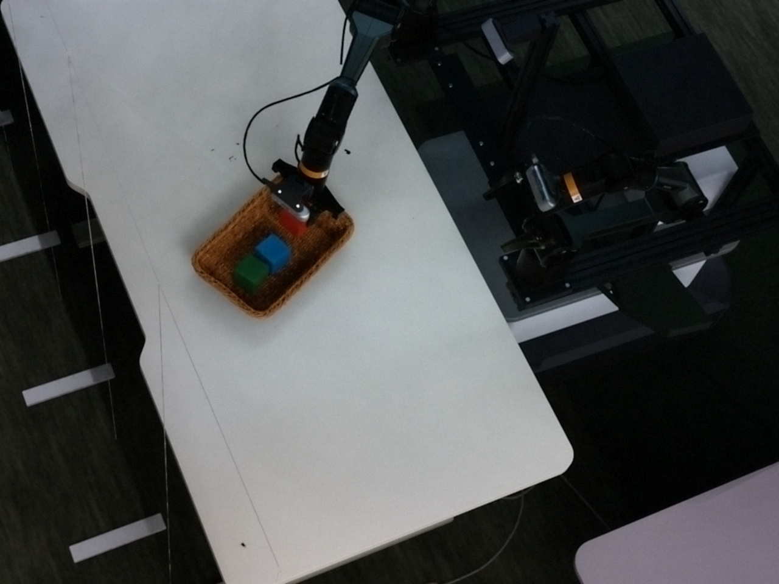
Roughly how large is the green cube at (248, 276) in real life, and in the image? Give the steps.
Actual size ~ 6.8 cm
Edges: (241, 288), (259, 260)
Size in pixels = sqrt((259 - 241)**2 + (288 - 260)**2) = 33 px
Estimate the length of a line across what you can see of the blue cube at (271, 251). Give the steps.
Actual size ~ 6.6 cm
Edges: (262, 240), (283, 266)
Size in pixels = sqrt((283 - 262)**2 + (266 - 240)**2) = 33 px
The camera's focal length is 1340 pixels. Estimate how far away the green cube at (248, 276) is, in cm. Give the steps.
Depth = focal length * actual size / size in pixels = 1340 * 6.8 / 33 = 276.1 cm
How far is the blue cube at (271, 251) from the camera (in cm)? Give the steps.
Depth = focal length * actual size / size in pixels = 1340 * 6.6 / 33 = 268.0 cm
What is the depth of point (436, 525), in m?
3.181
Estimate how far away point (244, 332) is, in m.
2.555
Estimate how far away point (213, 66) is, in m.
2.841
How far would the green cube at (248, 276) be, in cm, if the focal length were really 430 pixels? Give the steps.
Depth = focal length * actual size / size in pixels = 430 * 6.8 / 33 = 88.6 cm
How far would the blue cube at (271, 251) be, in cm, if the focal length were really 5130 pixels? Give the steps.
Depth = focal length * actual size / size in pixels = 5130 * 6.6 / 33 = 1026.0 cm
